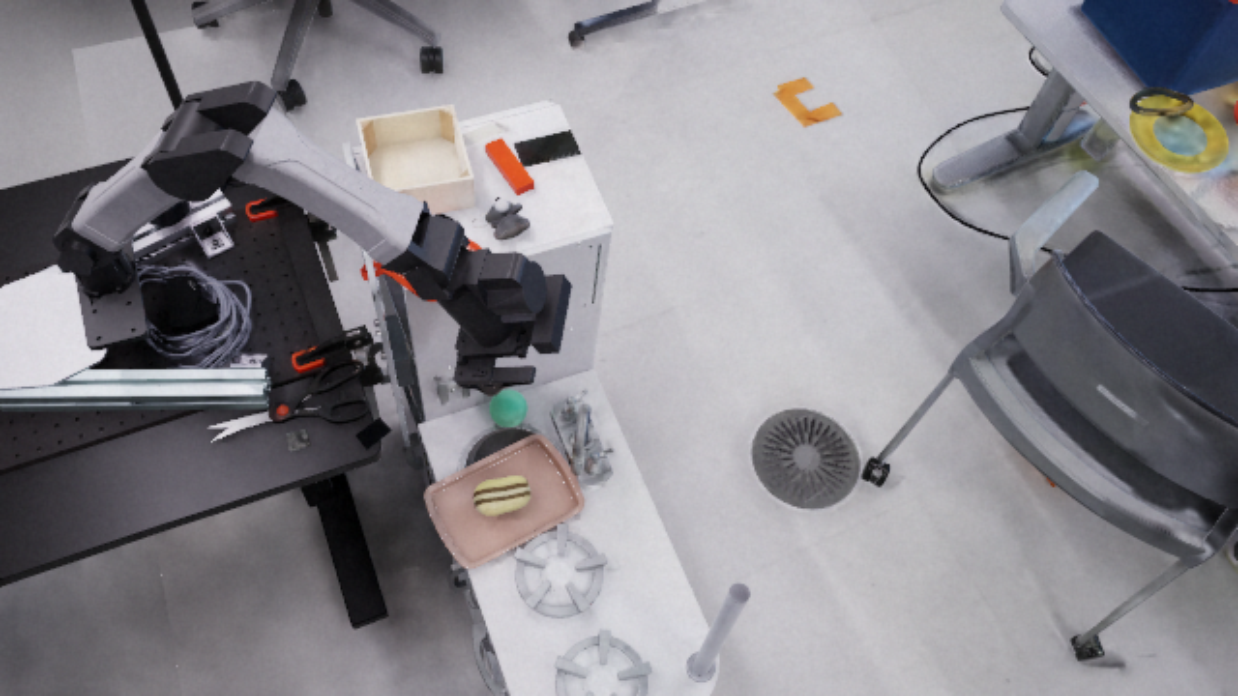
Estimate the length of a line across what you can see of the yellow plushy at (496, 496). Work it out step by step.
Physical size ≈ 8.4 cm
Opposite edges: (473, 500), (529, 491)
Size in pixels = sqrt((529 - 473)^2 + (500 - 491)^2) = 57 px
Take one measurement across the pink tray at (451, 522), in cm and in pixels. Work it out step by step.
Physical size ≈ 15.2 cm
Opposite edges: (483, 458), (525, 543)
Size in pixels = sqrt((525 - 483)^2 + (543 - 458)^2) = 95 px
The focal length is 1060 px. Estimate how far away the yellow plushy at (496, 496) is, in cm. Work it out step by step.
Distance from the camera = focal length * physical size / size in pixels = 1060 * 8.4 / 57 = 156.2 cm
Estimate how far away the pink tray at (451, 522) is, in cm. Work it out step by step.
Distance from the camera = focal length * physical size / size in pixels = 1060 * 15.2 / 95 = 169.6 cm
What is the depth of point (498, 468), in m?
1.650
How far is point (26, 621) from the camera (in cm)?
191.9
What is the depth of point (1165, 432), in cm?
157.3
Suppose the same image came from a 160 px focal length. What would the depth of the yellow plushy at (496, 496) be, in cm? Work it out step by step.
Distance from the camera = focal length * physical size / size in pixels = 160 * 8.4 / 57 = 23.6 cm
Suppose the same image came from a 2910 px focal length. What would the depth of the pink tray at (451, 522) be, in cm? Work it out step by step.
Distance from the camera = focal length * physical size / size in pixels = 2910 * 15.2 / 95 = 465.6 cm
